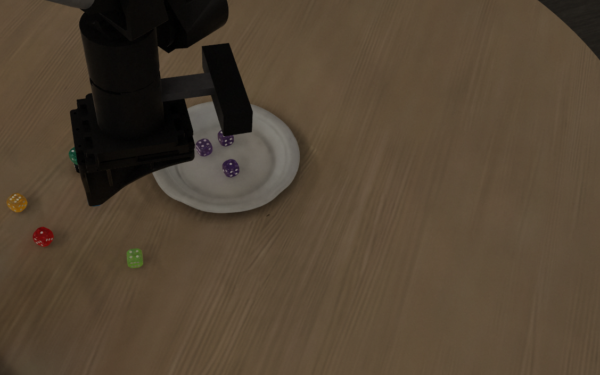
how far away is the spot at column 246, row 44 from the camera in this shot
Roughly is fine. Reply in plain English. Its depth is about 91 cm.
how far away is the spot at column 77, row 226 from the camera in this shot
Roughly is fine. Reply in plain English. Its depth is about 73 cm.
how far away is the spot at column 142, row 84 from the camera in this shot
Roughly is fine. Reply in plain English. Its depth is about 58 cm.
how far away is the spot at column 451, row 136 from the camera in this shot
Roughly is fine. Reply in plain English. Its depth is about 83 cm.
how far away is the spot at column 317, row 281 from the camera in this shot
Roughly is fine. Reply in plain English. Its depth is about 70 cm.
